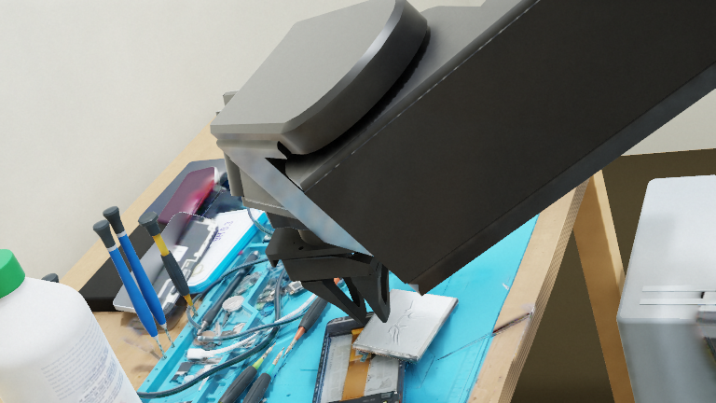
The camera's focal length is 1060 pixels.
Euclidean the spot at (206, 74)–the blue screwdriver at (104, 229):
60.0 centimeters
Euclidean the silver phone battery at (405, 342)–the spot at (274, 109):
42.1 centimeters
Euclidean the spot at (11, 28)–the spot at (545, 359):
115.5 centimeters
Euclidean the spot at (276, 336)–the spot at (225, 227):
20.3 centimeters
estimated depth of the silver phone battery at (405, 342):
85.4 centimeters
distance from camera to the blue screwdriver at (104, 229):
87.5 centimeters
